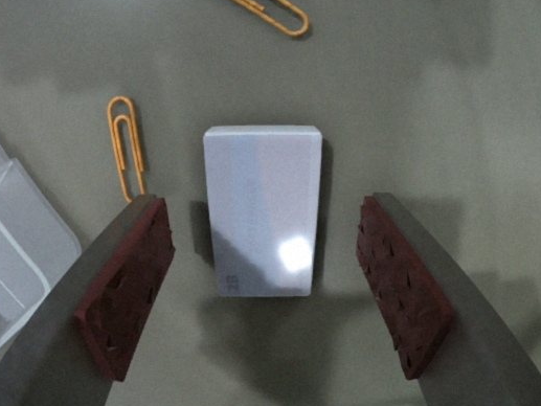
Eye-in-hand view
1. Across, is the eraser at (273, 182) bigger than 5 centimetres? Reply YES or NO.
NO
